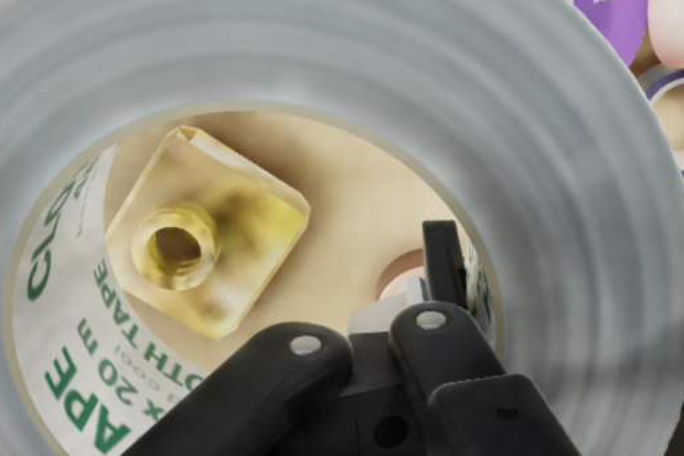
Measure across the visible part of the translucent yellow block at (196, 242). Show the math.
Actual span ~ 5.5 cm
Endpoints: (156, 307), (249, 160)
Span in the image = sqrt((249 - 156)**2 + (307 - 160)**2) = 174 px
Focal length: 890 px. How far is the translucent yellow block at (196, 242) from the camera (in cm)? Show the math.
Depth = focal length * actual span / span in the image = 890 * 5.5 / 174 = 28.1 cm
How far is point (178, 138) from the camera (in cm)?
25.8
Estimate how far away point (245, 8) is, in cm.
11.9
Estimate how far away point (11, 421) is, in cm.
14.1
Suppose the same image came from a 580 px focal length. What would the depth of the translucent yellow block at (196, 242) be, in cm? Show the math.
Depth = focal length * actual span / span in the image = 580 * 5.5 / 174 = 18.3 cm
